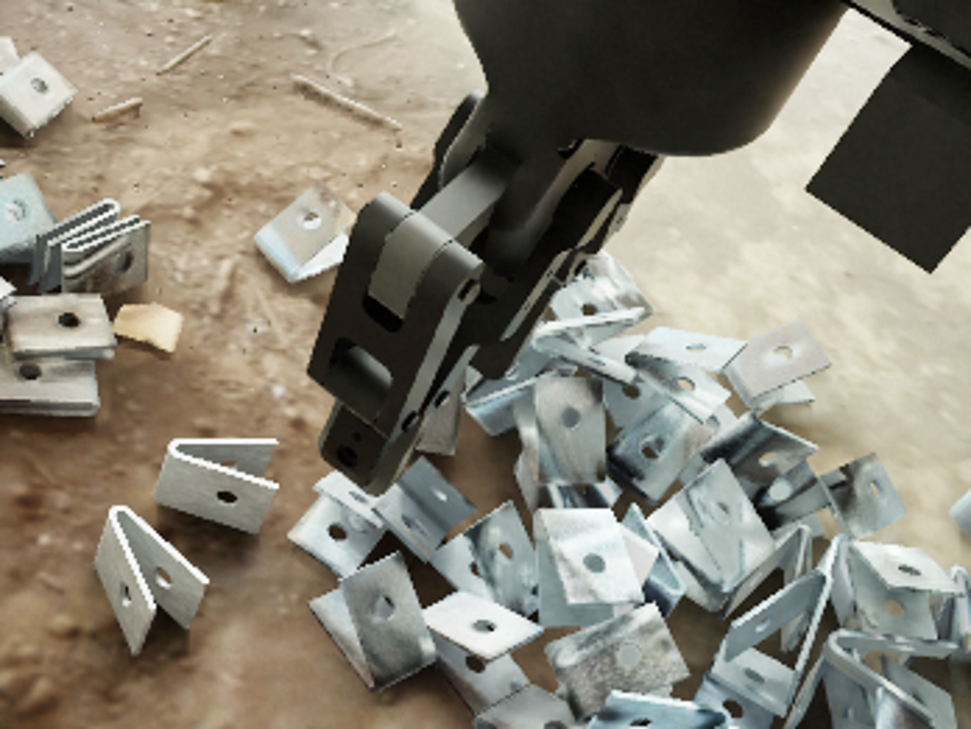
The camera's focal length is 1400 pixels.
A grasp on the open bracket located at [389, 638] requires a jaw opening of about 3 cm.
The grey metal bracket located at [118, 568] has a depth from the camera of 48 cm.
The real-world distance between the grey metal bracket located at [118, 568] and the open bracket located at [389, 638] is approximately 10 cm.
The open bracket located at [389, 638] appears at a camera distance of 50 cm.
